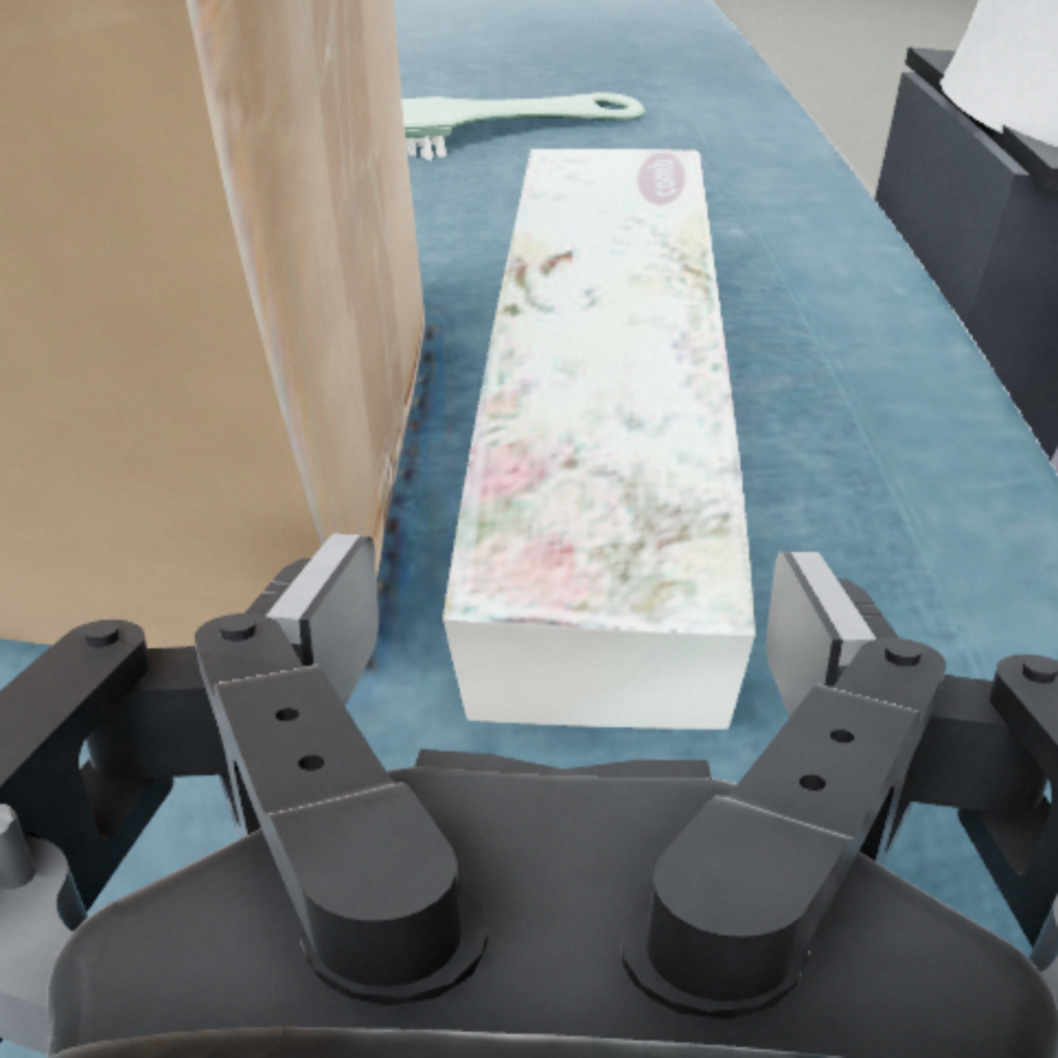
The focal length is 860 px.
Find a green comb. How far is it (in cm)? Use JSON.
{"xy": [450, 115], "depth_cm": 37.3}
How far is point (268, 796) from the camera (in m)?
0.066
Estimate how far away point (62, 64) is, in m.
0.086
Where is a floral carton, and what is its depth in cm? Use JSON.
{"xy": [601, 248], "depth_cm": 24.3}
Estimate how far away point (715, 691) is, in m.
0.168
